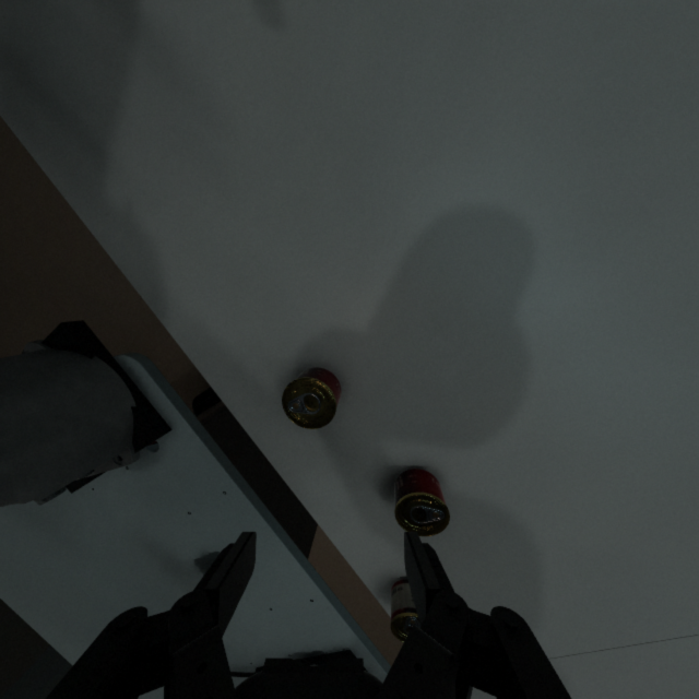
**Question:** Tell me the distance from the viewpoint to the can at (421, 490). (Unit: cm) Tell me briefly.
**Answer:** Close to 22.4 cm.

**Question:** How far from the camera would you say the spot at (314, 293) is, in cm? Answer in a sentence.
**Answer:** That's 22.4 cm.

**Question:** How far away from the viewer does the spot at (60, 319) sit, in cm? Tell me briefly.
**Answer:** About 121.8 cm.

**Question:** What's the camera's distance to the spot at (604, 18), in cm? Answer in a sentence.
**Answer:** I'd estimate 15.1 cm.

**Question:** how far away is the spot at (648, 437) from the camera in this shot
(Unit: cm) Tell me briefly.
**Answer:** Close to 21.3 cm.

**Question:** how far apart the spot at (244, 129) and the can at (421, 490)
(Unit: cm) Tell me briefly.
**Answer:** approx 37.0 cm

